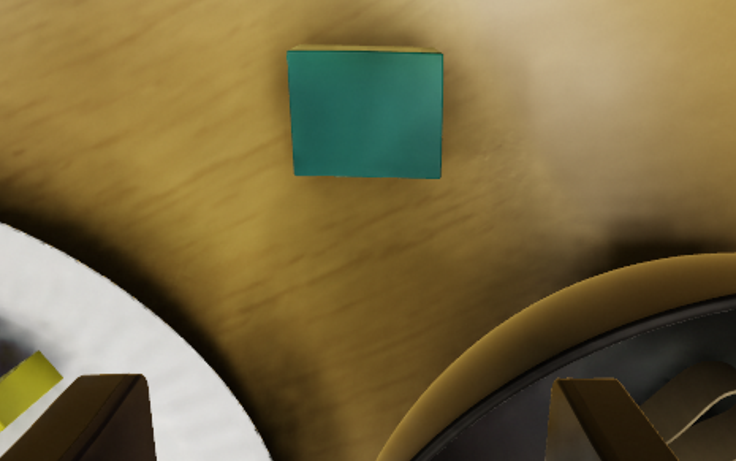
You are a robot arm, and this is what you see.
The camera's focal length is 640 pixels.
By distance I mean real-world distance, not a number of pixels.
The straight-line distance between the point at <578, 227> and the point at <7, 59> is 14.6 cm.
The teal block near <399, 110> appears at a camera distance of 13.2 cm.
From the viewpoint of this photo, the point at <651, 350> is 16.5 cm away.
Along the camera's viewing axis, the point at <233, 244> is 16.7 cm out.
